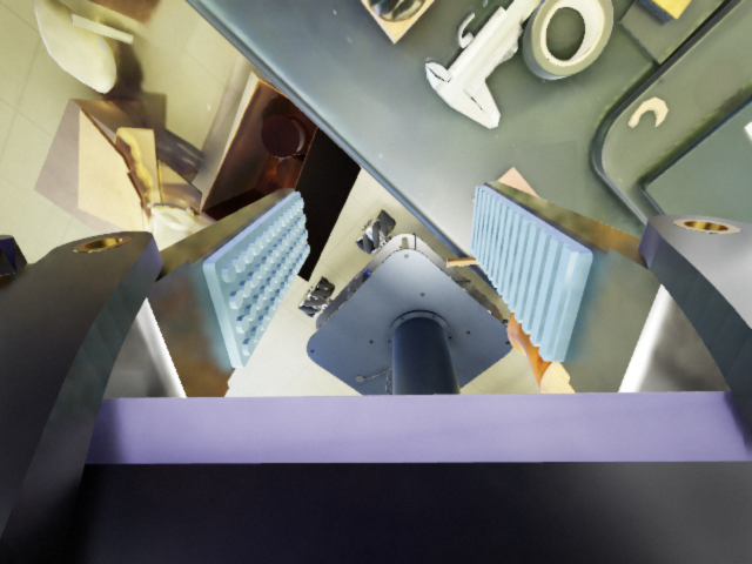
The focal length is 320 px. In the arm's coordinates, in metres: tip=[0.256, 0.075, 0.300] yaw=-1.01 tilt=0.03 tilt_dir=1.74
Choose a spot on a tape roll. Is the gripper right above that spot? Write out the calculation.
Tape roll: at (536, 56)
Where the gripper would land: (391, 160)
Error right in the picture ≈ 0.112 m
Error up in the picture ≈ 0.073 m
Picture right, in the arm's axes = (cos(yaw), sin(yaw)) = (cos(-1.01), sin(-1.01)) = (0.532, -0.847)
Picture up, in the arm's axes = (-sin(yaw), cos(yaw)) = (0.847, 0.532)
Move = error right * picture right + error up * picture up = 0.112 * (0.532, -0.847) + 0.073 * (0.847, 0.532) = (0.121, -0.056) m
New position = tip + move = (0.256, 0.075) + (0.121, -0.056) = (0.377, 0.019) m
Distance to move = sqrt(0.121^2 + (-0.056)^2) = 0.133 m
Lined up (within 0.02 m)? 0.133 >= 0.02, so no
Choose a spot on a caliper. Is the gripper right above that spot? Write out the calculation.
Caliper: at (488, 51)
Where the gripper would land: (391, 160)
Error right in the picture ≈ 0.078 m
Error up in the picture ≈ 0.081 m
Picture right, in the arm's axes = (cos(yaw), sin(yaw)) = (cos(-1.01), sin(-1.01)) = (0.532, -0.847)
Picture up, in the arm's axes = (-sin(yaw), cos(yaw)) = (0.847, 0.532)
Move = error right * picture right + error up * picture up = 0.078 * (0.532, -0.847) + 0.081 * (0.847, 0.532) = (0.110, -0.023) m
New position = tip + move = (0.256, 0.075) + (0.110, -0.023) = (0.366, 0.052) m
Distance to move = sqrt(0.110^2 + (-0.023)^2) = 0.112 m
Lined up (within 0.02 m)? 0.112 >= 0.02, so no
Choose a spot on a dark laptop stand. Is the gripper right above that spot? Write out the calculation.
Dark laptop stand: at (703, 101)
Where the gripper would land: (391, 160)
Error right in the picture ≈ 0.247 m
Error up in the picture ≈ 0.038 m
Picture right, in the arm's axes = (cos(yaw), sin(yaw)) = (cos(-1.01), sin(-1.01)) = (0.532, -0.847)
Picture up, in the arm's axes = (-sin(yaw), cos(yaw)) = (0.847, 0.532)
Move = error right * picture right + error up * picture up = 0.247 * (0.532, -0.847) + 0.038 * (0.847, 0.532) = (0.164, -0.189) m
New position = tip + move = (0.256, 0.075) + (0.164, -0.189) = (0.420, -0.114) m
Distance to move = sqrt(0.164^2 + (-0.189)^2) = 0.250 m
Lined up (within 0.02 m)? 0.250 >= 0.02, so no
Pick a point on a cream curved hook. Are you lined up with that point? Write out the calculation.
Cream curved hook: at (655, 106)
Where the gripper would land: (391, 160)
Error right in the picture ≈ 0.209 m
Error up in the picture ≈ 0.036 m
Picture right, in the arm's axes = (cos(yaw), sin(yaw)) = (cos(-1.01), sin(-1.01)) = (0.532, -0.847)
Picture up, in the arm's axes = (-sin(yaw), cos(yaw)) = (0.847, 0.532)
Move = error right * picture right + error up * picture up = 0.209 * (0.532, -0.847) + 0.036 * (0.847, 0.532) = (0.142, -0.158) m
New position = tip + move = (0.256, 0.075) + (0.142, -0.158) = (0.398, -0.083) m
Distance to move = sqrt(0.142^2 + (-0.158)^2) = 0.212 m
Lined up (within 0.02 m)? 0.212 >= 0.02, so no
